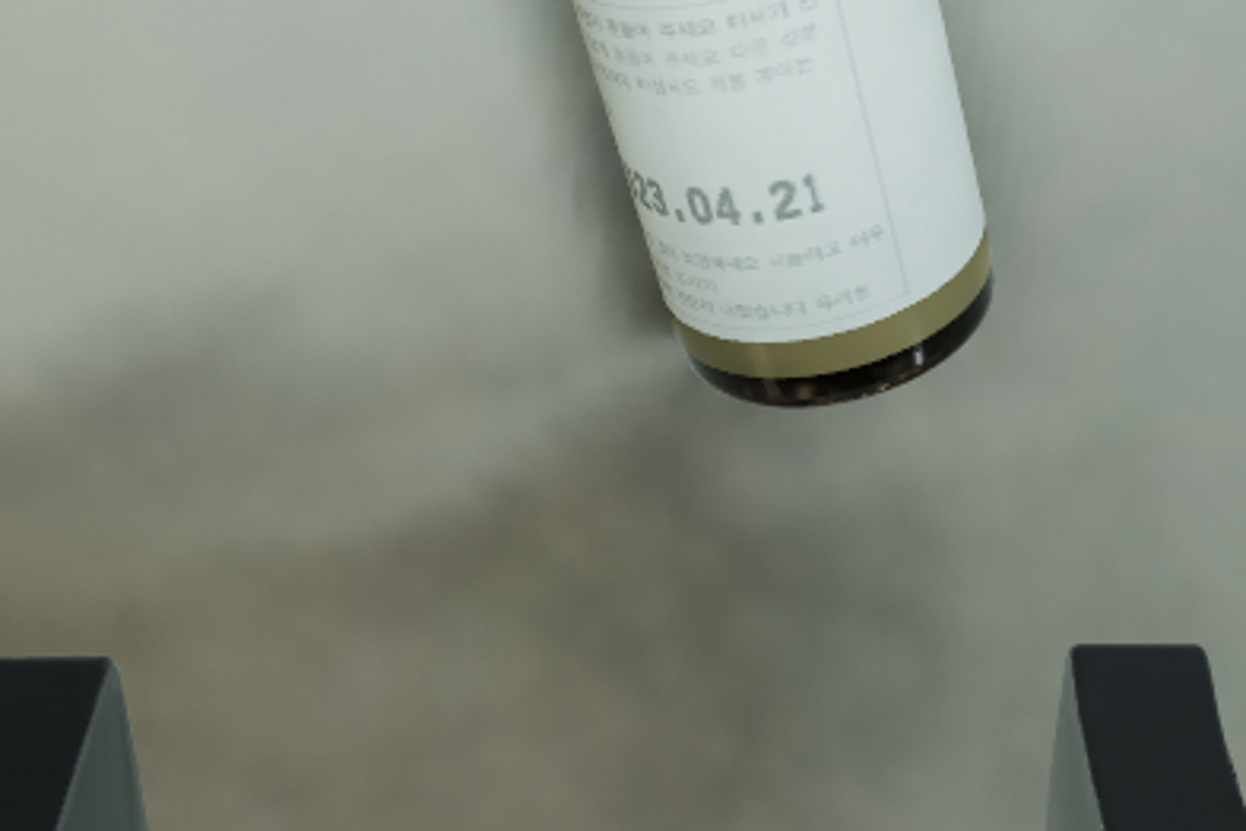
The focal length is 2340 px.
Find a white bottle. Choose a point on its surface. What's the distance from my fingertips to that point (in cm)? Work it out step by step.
Where the fingertips would meet: pixel (605, 752), depth ≈ 13.6 cm
White bottle: pixel (819, 274), depth ≈ 15.8 cm
Ahead = object depth - fingertip depth = 15.8 - 13.6 = 2.2 cm
Right of the fingertips ≈ 1.3 cm
Down from the fingertips ≈ -3.0 cm
Distance = sqrt(ahead^2 + right^2 + down^2) = sqrt(2.2^2 + 1.3^2 + (-3.0)^2) = 3.9 cm
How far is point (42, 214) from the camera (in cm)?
18.2
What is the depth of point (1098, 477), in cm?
19.7
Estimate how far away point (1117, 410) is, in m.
0.193
